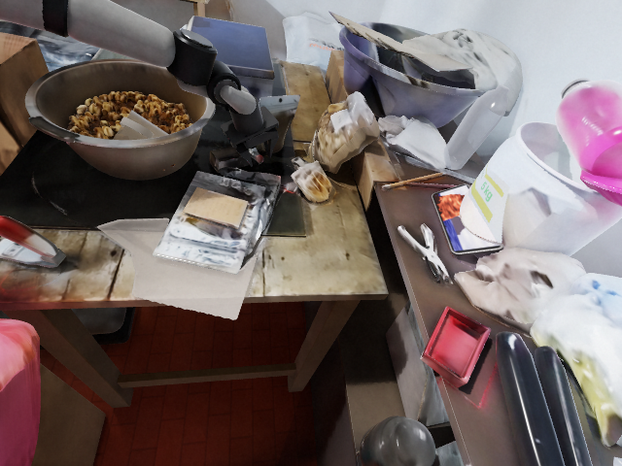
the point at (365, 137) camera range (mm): 679
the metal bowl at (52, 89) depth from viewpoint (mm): 568
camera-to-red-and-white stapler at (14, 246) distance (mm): 487
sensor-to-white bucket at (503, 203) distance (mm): 489
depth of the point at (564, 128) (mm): 470
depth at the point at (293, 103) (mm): 709
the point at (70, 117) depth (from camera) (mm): 586
